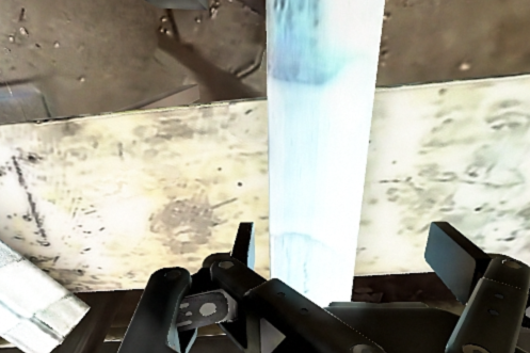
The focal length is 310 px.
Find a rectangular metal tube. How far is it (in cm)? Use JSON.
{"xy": [321, 148], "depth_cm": 23.4}
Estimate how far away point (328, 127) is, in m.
0.227
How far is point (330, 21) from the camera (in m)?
0.201
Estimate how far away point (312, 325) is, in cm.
7.8
